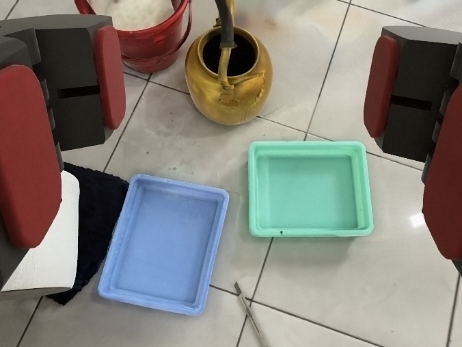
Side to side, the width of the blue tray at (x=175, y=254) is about 21.4 centimeters.
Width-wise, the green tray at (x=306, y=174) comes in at 26.8 centimeters.
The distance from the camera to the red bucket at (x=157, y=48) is 87.4 centimeters.
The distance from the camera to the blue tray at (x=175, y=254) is 83.7 centimeters.
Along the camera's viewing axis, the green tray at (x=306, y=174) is 90.5 centimeters out.
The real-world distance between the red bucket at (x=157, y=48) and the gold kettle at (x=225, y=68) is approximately 23.4 centimeters.
